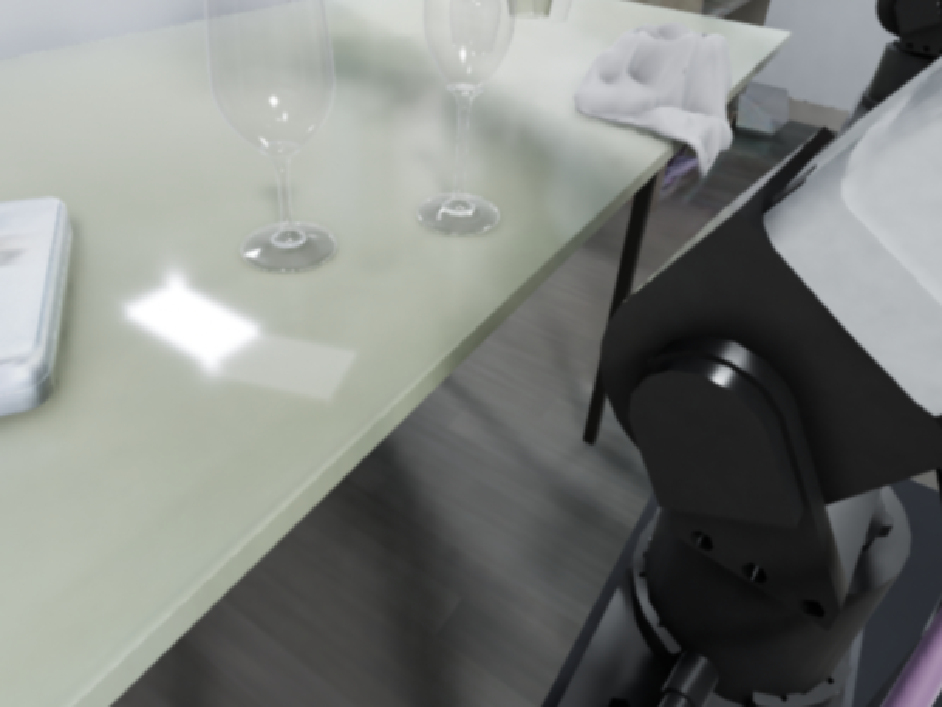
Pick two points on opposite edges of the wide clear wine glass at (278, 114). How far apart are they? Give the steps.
True span ≈ 5.3 cm
Edges: (224, 119), (330, 111)
Apparent span = sqrt((330 - 224)^2 + (119 - 111)^2) = 106 px
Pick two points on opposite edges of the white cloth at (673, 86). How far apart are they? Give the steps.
True span ≈ 12.8 cm
Edges: (606, 49), (726, 117)
Apparent span = sqrt((726 - 606)^2 + (117 - 49)^2) = 138 px
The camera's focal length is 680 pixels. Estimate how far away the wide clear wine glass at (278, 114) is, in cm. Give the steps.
Depth = focal length * true span / apparent span = 680 * 5.3 / 106 = 34.0 cm
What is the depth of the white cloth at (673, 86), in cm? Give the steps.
Depth = focal length * true span / apparent span = 680 * 12.8 / 138 = 63.1 cm
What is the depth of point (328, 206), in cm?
45.4
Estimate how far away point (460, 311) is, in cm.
36.7
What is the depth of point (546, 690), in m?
0.903
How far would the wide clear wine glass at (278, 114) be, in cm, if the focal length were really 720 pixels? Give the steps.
Depth = focal length * true span / apparent span = 720 * 5.3 / 106 = 36.0 cm
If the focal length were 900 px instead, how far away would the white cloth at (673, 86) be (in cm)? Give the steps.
Depth = focal length * true span / apparent span = 900 * 12.8 / 138 = 83.5 cm
